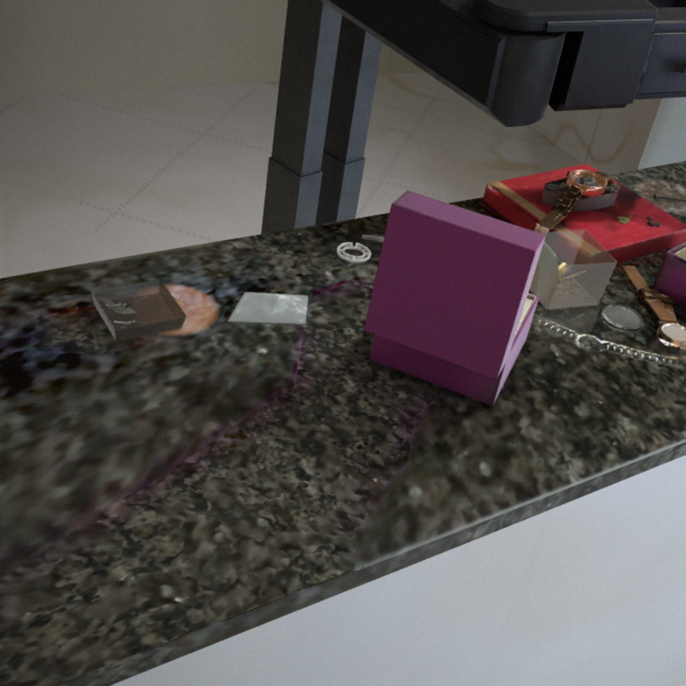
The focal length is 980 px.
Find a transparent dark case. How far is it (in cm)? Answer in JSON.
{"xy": [141, 300], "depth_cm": 84.4}
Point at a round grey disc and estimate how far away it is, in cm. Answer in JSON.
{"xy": [620, 320], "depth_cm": 92.8}
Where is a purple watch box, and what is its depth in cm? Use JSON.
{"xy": [422, 310], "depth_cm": 73.8}
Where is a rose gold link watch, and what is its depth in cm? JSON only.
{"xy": [580, 181], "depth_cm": 104.8}
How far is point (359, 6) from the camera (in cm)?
100.9
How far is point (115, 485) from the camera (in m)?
0.67
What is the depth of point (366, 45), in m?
1.44
